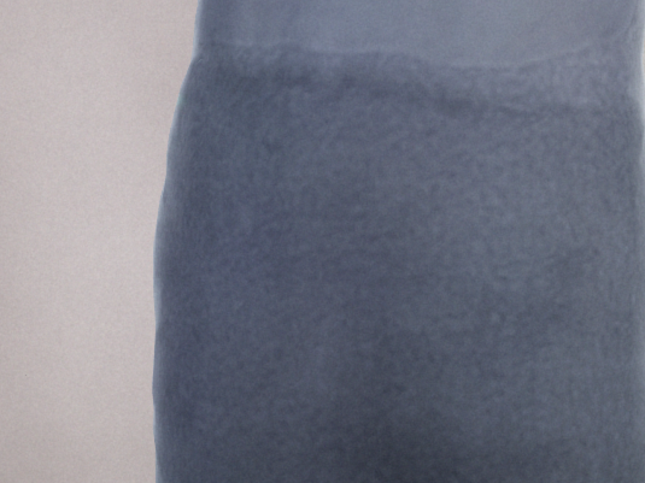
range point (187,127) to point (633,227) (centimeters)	7.3
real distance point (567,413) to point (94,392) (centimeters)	23.5
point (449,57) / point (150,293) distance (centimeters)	22.4
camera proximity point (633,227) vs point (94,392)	point (633,227)
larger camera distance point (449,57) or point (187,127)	point (187,127)
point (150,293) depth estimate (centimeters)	31.6
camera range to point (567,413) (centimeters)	12.0
